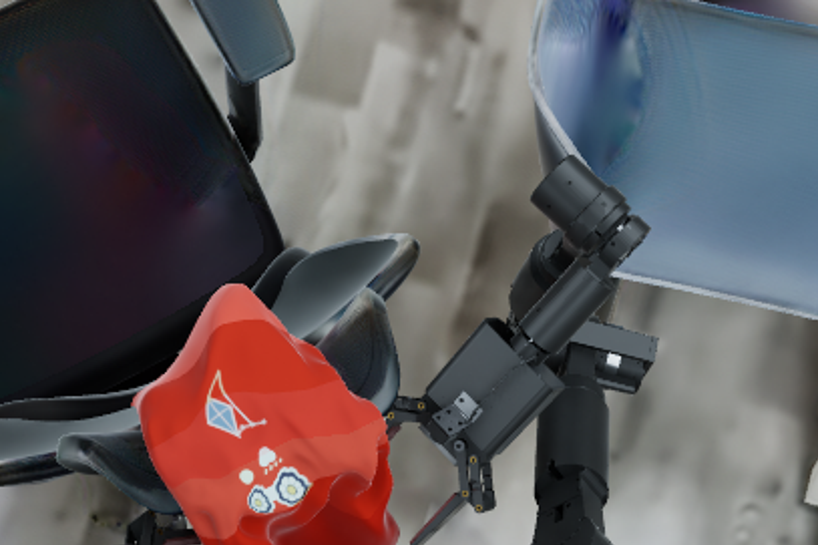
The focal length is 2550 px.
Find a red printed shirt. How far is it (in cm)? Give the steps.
Pixel: (284, 479)
Edge pixels: (195, 530), (343, 382)
Apparent size = sqrt((343 - 195)^2 + (530 - 382)^2) = 209 px
True size ≈ 19.7 cm
Depth = focal length * true size / apparent size = 2550 * 19.7 / 209 = 240.4 cm
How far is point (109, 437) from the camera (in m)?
2.431
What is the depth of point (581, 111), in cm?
315.5
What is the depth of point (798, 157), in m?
3.208
